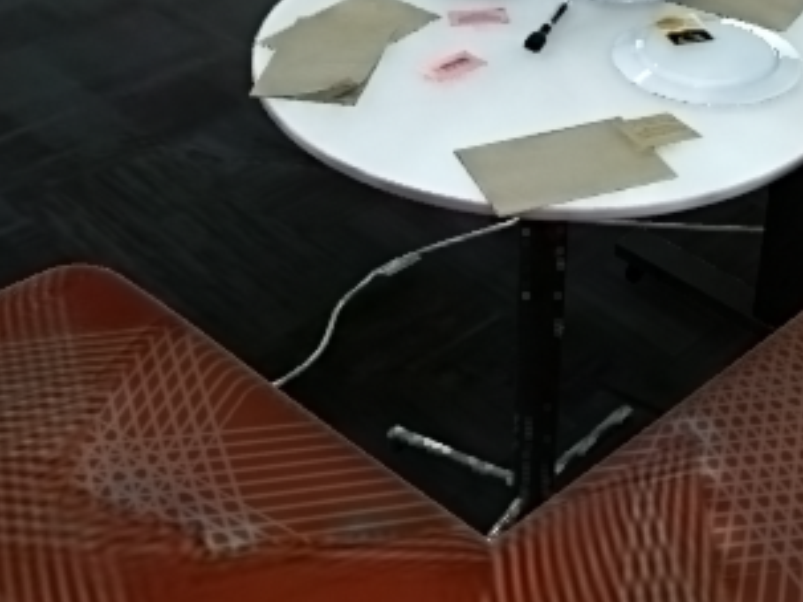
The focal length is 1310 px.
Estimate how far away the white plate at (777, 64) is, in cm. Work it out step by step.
True size ≈ 18.6 cm
Opposite edges: (612, 60), (800, 60)
Apparent size = 800 - 612 = 188 px
Depth = focal length · true size / apparent size = 1310 · 18.6 / 188 = 129.6 cm
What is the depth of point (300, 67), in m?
1.280
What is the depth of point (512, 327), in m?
2.042
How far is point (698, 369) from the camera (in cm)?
196.0
